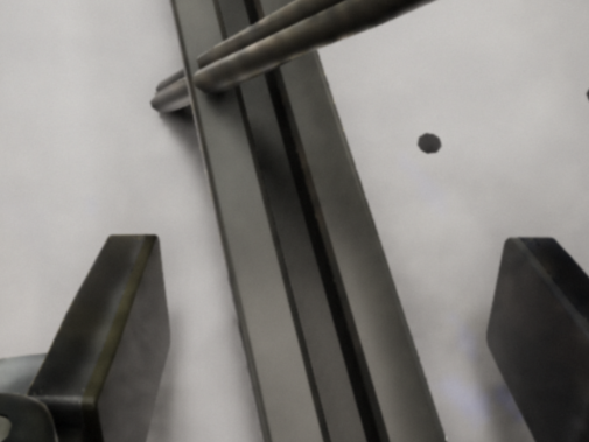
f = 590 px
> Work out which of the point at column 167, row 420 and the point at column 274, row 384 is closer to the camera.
The point at column 274, row 384
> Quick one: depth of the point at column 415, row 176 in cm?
13 cm
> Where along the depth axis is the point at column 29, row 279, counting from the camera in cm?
11 cm
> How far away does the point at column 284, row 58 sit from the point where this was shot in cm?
8 cm
